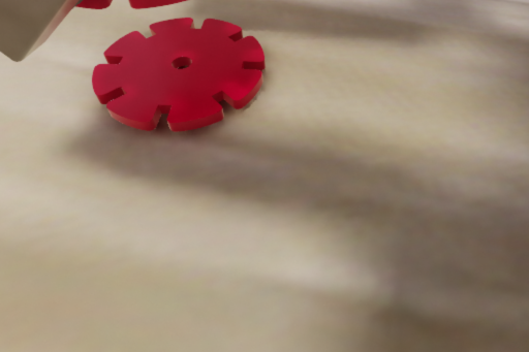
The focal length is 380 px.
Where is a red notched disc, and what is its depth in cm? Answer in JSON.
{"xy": [212, 52], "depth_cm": 7.7}
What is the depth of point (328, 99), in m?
0.073
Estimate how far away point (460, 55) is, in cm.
8.5
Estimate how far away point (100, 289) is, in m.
0.048
